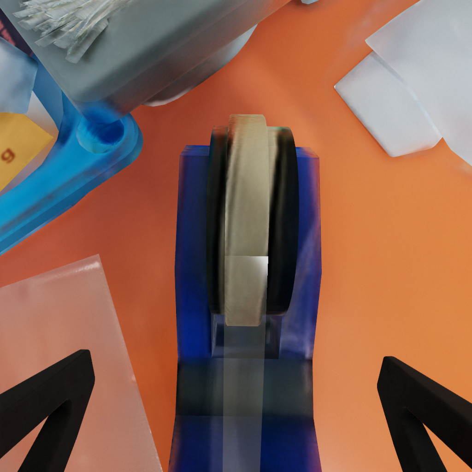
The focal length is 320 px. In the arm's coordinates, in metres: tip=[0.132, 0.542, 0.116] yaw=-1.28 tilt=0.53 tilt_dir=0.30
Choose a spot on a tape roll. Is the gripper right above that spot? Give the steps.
Tape roll: pixel (262, 164)
Where the gripper would land: (236, 334)
Offset right in the image ≈ 0.006 m
Offset up in the image ≈ 0.062 m
Image right, in the arm's axes = (cos(yaw), sin(yaw)) = (cos(-1.28), sin(-1.28)) = (0.287, -0.958)
Image up, in the arm's axes = (-sin(yaw), cos(yaw)) = (0.958, 0.287)
Move = offset right × image right + offset up × image up = 0.006 × (0.287, -0.958) + 0.062 × (0.958, 0.287) = (0.061, 0.012) m
New position = tip + move = (0.132, 0.542) + (0.061, 0.012) = (0.193, 0.554) m
Distance to move = √(0.061² + 0.012²) = 0.062 m
Lined up (within 0.02 m)? 0.062 ≥ 0.02, so no
